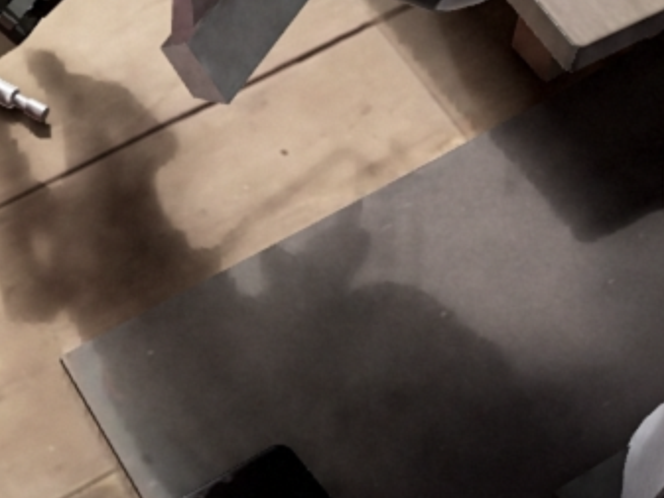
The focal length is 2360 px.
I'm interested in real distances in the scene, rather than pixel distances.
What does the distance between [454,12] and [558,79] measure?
73 mm

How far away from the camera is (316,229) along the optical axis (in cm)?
126.5

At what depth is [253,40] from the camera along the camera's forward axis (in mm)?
1154

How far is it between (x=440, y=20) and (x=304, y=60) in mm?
85

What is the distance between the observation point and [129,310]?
123.4cm

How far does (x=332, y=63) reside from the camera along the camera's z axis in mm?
1333

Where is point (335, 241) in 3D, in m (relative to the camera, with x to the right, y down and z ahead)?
(0.002, -0.004, 1.262)

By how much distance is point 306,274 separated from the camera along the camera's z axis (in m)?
1.25

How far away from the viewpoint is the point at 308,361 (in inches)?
48.07

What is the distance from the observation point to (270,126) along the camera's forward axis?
1.31 meters

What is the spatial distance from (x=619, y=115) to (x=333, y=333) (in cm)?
21.9

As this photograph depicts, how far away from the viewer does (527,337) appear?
1.24 meters

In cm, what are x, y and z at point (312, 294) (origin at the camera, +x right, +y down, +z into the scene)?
(-1.0, 2.4, 124.3)

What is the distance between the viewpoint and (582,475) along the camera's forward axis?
118.0 centimetres

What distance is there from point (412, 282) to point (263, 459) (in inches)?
5.55

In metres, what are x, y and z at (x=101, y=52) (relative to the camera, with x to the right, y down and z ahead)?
(-0.130, -0.111, 1.323)
